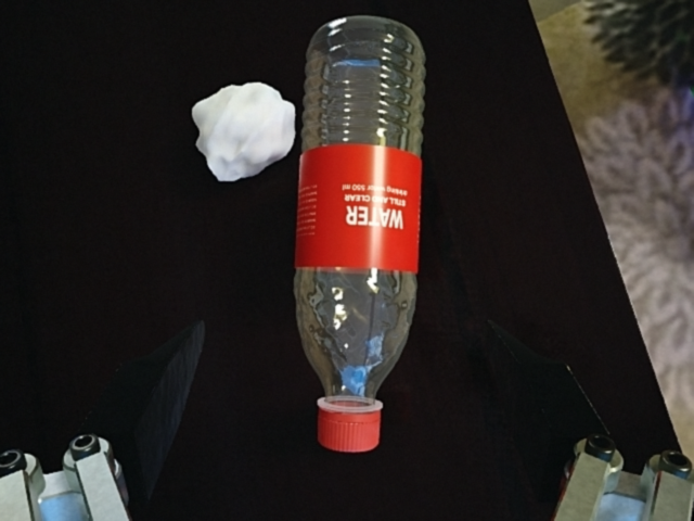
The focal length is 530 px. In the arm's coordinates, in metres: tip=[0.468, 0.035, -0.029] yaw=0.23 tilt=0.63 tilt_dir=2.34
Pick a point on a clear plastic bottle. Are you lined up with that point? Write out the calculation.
Clear plastic bottle: pixel (368, 251)
Where the gripper would land if it went straight down: (396, 313)
Gap right in the picture ≈ -0.010 m
Gap up in the picture ≈ 0.028 m
Picture right, in the arm's axes = (cos(yaw), sin(yaw)) = (cos(0.23), sin(0.23)) = (0.974, 0.228)
Picture up, in the arm's axes = (-sin(yaw), cos(yaw)) = (-0.228, 0.974)
Move = gap right · picture right + gap up · picture up = -0.010 · (0.974, 0.228) + 0.028 · (-0.228, 0.974) = (-0.016, 0.025) m
Goal = tip + move = (0.468, 0.035) + (-0.016, 0.025) = (0.452, 0.060) m
Length of the move = √((-0.016)² + 0.025²) = 0.030 m
Lined up (within 0.02 m)? 0.030 ≥ 0.02, so no
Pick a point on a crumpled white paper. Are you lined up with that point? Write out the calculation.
Crumpled white paper: pixel (261, 116)
Where the gripper would land if it went straight down: (396, 313)
Gap right in the picture ≈ -0.080 m
Gap up in the picture ≈ 0.108 m
Picture right, in the arm's axes = (cos(yaw), sin(yaw)) = (cos(0.23), sin(0.23)) = (0.974, 0.228)
Picture up, in the arm's axes = (-sin(yaw), cos(yaw)) = (-0.228, 0.974)
Move = gap right · picture right + gap up · picture up = -0.080 · (0.974, 0.228) + 0.108 · (-0.228, 0.974) = (-0.103, 0.087) m
Goal = tip + move = (0.468, 0.035) + (-0.103, 0.087) = (0.365, 0.122) m
Length of the move = √((-0.103)² + 0.087²) = 0.135 m
Lined up (within 0.02 m)? 0.135 ≥ 0.02, so no
